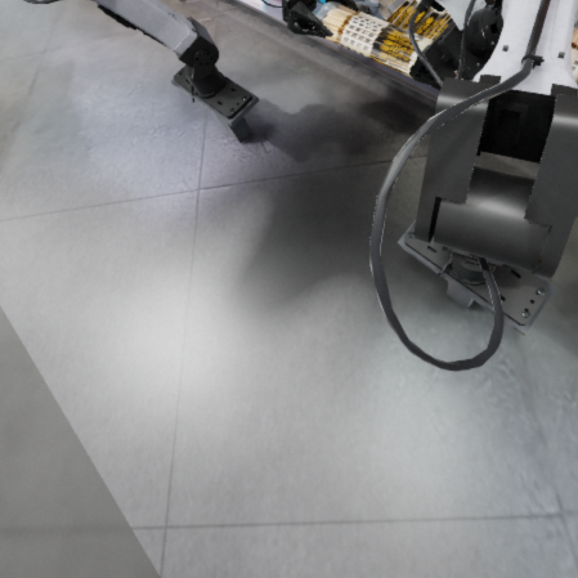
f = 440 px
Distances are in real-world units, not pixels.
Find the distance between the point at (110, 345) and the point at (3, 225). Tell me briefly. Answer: About 47.9 cm.
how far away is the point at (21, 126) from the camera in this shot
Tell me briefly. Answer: Roughly 123.3 cm.
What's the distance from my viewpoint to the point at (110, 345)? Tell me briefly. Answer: 97.9 cm, roughly.
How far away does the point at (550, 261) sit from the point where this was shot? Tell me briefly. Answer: 26.7 cm from the camera.
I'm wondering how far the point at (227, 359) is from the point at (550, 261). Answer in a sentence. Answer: My estimate is 70.2 cm.
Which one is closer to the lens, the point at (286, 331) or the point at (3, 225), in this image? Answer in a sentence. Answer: The point at (286, 331) is closest.
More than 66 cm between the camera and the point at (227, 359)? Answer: Yes
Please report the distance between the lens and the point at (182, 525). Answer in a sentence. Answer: I'd estimate 86.3 cm.
